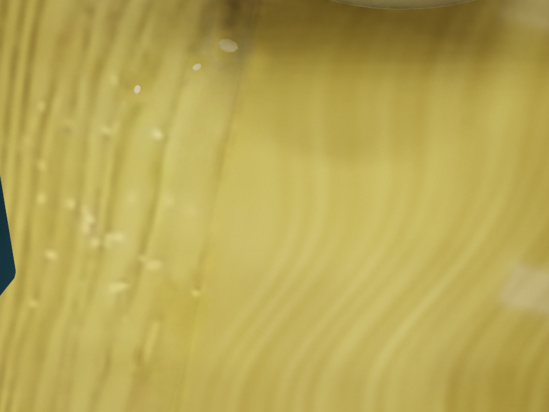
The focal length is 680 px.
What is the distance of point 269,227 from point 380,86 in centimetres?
5.9

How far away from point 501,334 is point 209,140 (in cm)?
12.4

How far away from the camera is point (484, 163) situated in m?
0.213

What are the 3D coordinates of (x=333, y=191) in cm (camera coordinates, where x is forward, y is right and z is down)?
(21.8, 1.9, -0.5)

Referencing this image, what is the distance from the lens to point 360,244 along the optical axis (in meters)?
0.226

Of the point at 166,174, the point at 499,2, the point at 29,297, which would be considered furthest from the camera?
the point at 29,297

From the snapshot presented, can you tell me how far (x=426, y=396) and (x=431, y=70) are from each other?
0.405 ft

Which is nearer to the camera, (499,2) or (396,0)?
(396,0)

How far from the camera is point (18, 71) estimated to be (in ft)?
0.674

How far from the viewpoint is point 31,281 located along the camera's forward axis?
9.34 inches

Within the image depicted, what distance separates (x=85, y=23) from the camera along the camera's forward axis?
19.9 cm

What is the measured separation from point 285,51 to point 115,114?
57mm

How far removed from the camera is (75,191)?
0.728 feet

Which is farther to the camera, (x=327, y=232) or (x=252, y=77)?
(x=327, y=232)

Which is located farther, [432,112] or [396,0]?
[432,112]

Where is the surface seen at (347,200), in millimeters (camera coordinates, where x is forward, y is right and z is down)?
(220, 24, -2)

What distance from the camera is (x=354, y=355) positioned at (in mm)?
246

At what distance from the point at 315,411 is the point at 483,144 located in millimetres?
119

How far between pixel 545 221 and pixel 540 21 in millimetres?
66

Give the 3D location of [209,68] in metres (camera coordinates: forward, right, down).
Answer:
(0.203, -0.020, -0.041)

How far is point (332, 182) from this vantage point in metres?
0.217

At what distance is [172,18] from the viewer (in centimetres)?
19.7

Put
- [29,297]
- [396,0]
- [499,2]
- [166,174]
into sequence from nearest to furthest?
1. [396,0]
2. [499,2]
3. [166,174]
4. [29,297]
